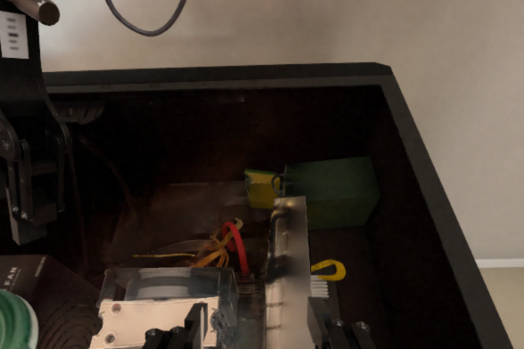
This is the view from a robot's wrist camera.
Of the spot at (394, 107) and the spot at (43, 327), the one with less distance to the fingertips is the spot at (43, 327).
Moving straight along its axis, the tool tip reaches the level of the red cable at (242, 257) after 0.167 m.
With respect to the fingers, the red cable at (242, 257) is located on the left.
Along where the gripper points, the separation between its tips and the spot at (64, 292) is 0.084 m.
Compared with the fingertips, the spot at (64, 292) sits off to the side by 0.157 m left.
